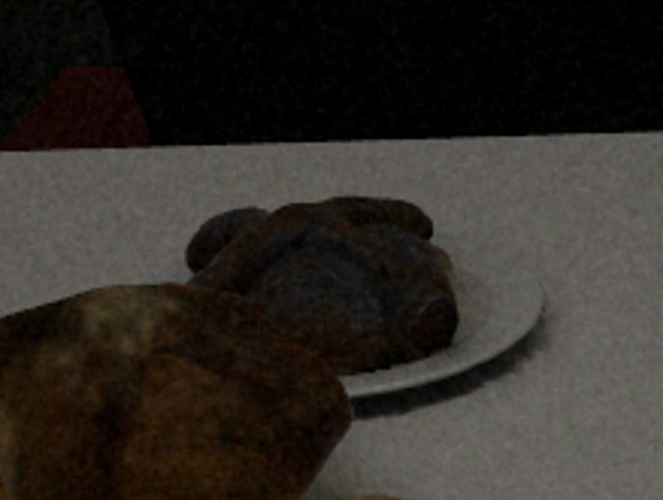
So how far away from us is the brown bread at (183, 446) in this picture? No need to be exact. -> Estimated at 55 cm.
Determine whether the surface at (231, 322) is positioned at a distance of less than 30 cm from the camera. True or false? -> False.
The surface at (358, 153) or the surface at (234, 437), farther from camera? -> It's the surface at (358, 153).
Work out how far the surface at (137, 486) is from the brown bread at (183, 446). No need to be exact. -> About 2 cm apart.
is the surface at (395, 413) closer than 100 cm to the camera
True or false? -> True.
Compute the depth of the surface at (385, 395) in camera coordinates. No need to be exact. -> 72 cm from the camera.
